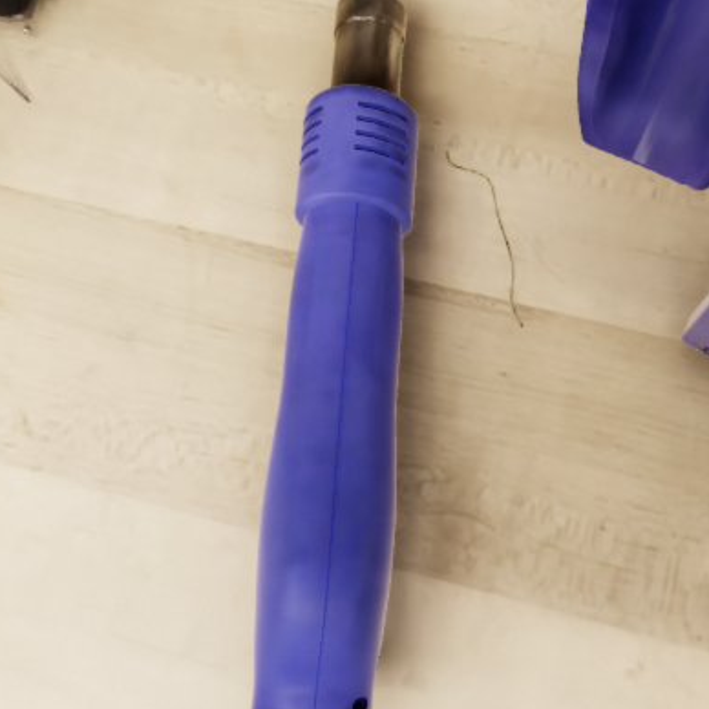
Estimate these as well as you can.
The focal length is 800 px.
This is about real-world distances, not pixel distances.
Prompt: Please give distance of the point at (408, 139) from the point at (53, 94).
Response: about 13.9 cm

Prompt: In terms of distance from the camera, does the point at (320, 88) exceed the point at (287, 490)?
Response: yes

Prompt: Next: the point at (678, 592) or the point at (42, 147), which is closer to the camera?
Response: the point at (678, 592)

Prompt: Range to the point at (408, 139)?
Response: about 24.8 cm

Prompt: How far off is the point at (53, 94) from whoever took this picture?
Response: about 30.5 cm

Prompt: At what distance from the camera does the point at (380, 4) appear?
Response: about 26.0 cm

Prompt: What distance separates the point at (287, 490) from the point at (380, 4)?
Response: about 15.8 cm

